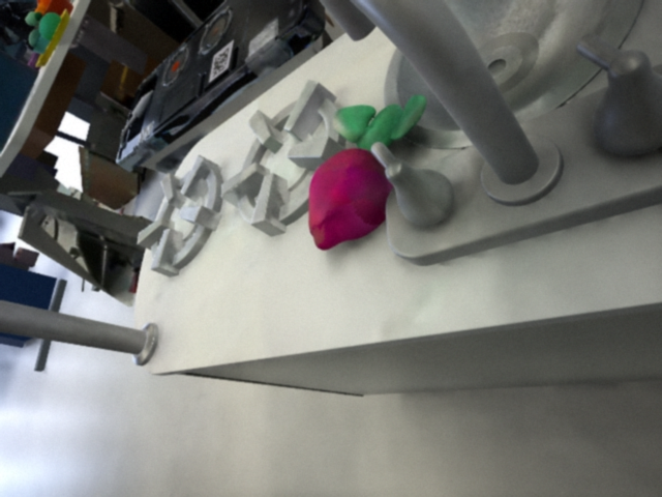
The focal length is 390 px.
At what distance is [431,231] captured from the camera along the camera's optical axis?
21.4 cm

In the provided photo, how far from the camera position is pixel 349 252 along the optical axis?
27.1 centimetres

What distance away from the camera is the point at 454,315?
20.6 centimetres

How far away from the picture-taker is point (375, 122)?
0.268 metres

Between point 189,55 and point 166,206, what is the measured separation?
0.807 m

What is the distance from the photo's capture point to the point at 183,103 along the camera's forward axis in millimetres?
1001

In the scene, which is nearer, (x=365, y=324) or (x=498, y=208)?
(x=498, y=208)

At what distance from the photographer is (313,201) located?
254mm

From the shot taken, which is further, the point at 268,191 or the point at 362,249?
the point at 268,191

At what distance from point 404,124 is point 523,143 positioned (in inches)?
3.49

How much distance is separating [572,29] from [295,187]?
0.222m

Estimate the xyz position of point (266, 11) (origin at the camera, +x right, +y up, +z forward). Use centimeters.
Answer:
(-14.0, 51.3, 84.2)

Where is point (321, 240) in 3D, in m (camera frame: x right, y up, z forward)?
(-0.006, 0.005, 0.250)

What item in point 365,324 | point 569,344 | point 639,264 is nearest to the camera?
point 639,264

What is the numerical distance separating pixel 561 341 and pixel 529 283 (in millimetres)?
96

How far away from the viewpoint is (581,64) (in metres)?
0.206

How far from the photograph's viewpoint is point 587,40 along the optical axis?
149 millimetres
